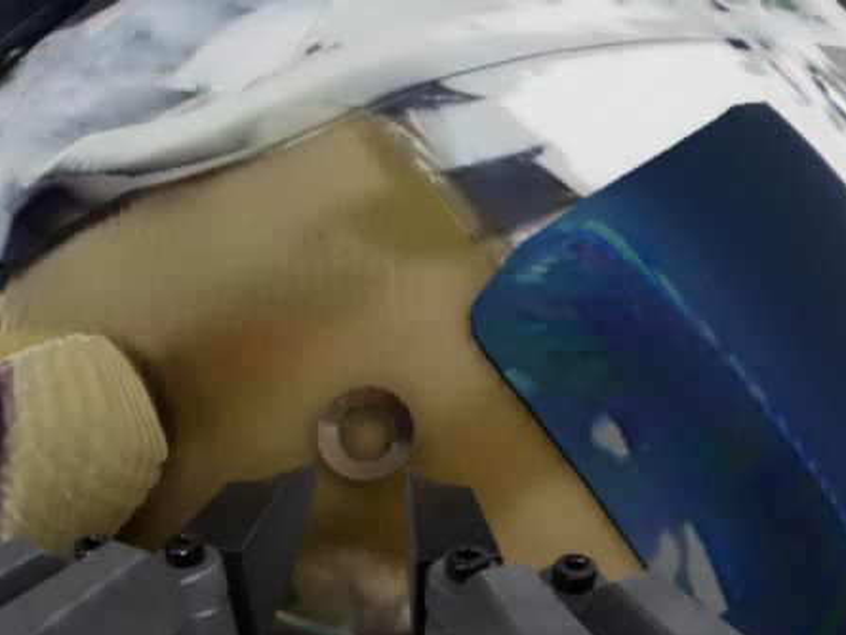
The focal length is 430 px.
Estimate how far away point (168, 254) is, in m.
0.171
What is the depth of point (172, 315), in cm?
16.3
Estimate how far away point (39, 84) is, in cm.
24.0
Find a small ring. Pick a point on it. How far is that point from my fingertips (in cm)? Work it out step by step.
Where the fingertips would meet: pixel (360, 474), depth ~ 11.6 cm
Small ring: pixel (326, 424), depth ~ 14.2 cm
Forward = object depth - fingertip depth = 14.2 - 11.6 = 2.6 cm
Right of the fingertips ~ -1.3 cm
Down from the fingertips ~ -1.0 cm
Straight-line distance = sqrt(forward**2 + right**2 + down**2) = sqrt(2.6**2 + (-1.3)**2 + (-1.0)**2) = 3.1 cm
